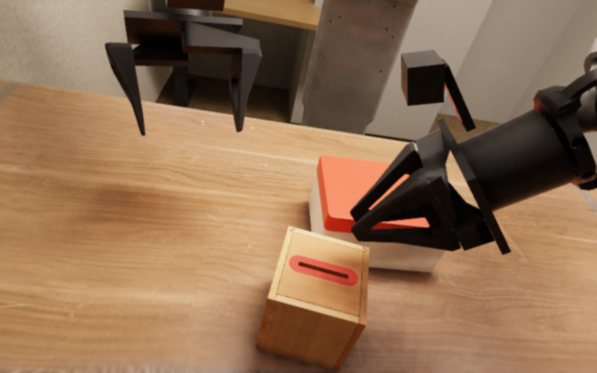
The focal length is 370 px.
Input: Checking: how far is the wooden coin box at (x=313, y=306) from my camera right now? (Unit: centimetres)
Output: 30.0
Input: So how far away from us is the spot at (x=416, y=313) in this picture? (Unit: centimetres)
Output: 41.8
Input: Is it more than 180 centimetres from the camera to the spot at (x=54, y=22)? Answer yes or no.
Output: No
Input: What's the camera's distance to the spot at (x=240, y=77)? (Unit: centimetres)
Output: 35.8
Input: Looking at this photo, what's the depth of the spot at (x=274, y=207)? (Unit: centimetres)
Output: 50.6
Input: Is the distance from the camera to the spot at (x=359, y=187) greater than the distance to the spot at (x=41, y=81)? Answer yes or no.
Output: No
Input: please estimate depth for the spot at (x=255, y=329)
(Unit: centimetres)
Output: 36.8
